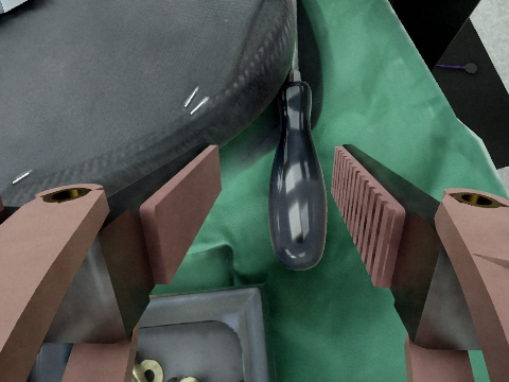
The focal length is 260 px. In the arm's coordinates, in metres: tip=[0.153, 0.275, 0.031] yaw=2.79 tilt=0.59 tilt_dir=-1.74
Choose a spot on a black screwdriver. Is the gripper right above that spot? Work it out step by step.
Black screwdriver: at (296, 227)
Where the gripper would land: (284, 184)
Error right in the picture ~ 0.006 m
Error up in the picture ~ -0.023 m
Picture right, in the arm's axes = (cos(yaw), sin(yaw)) = (cos(2.79), sin(2.79)) = (-0.939, 0.344)
Picture up, in the arm's axes = (-sin(yaw), cos(yaw)) = (-0.344, -0.939)
Move = error right * picture right + error up * picture up = 0.006 * (-0.939, 0.344) + (-0.023) * (-0.344, -0.939) = (0.002, 0.024) m
Target = tip + move = (0.153, 0.275) + (0.002, 0.024) = (0.155, 0.299) m
Distance to move = sqrt(0.002**2 + 0.024**2) = 0.024 m
Lined up (within 0.02 m)? 0.024 >= 0.02, so no
